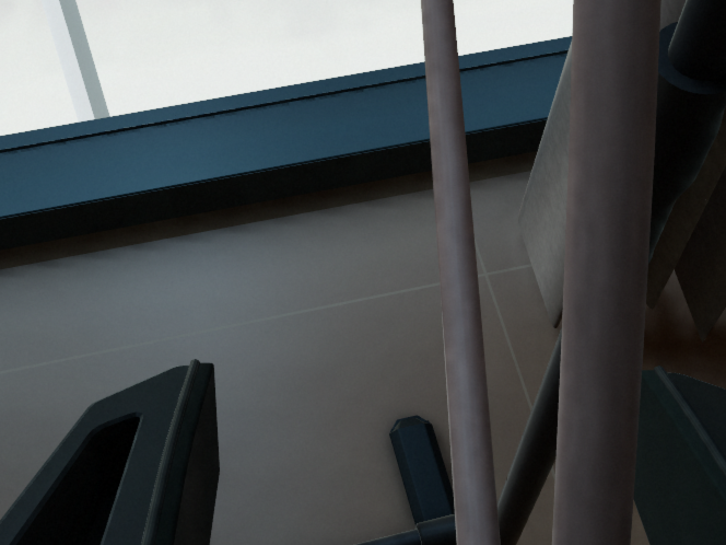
Input: The spot at 529,162 and the wire hanger at 621,53: which of them is farther from the lens?
A: the wire hanger at 621,53 B: the spot at 529,162
Output: B: the spot at 529,162
Input: The spot at 686,239 and the spot at 489,193: which of them is farther from the lens?
A: the spot at 686,239 B: the spot at 489,193
Output: B: the spot at 489,193
Input: How far is the spot at 10,406 from the wire hanger at 621,53?
A: 1764 millimeters B: 1089 millimeters
Output: B: 1089 millimeters
Input: Report the depth value at the spot at 369,422.
A: 2004 millimeters B: 3752 millimeters C: 572 millimeters D: 1071 millimeters
Output: D: 1071 millimeters
